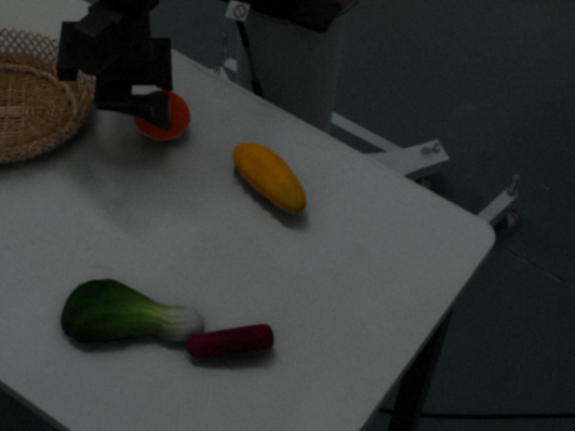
### What distance is the green leafy vegetable from the camera at? (in m) Just the number.
1.54

### Report the longest visible dimension of the purple red sweet potato. (in m) Just the number.
0.11

### Set the gripper width for the purple red sweet potato: how wide is it? (in m) Just the number.
0.03

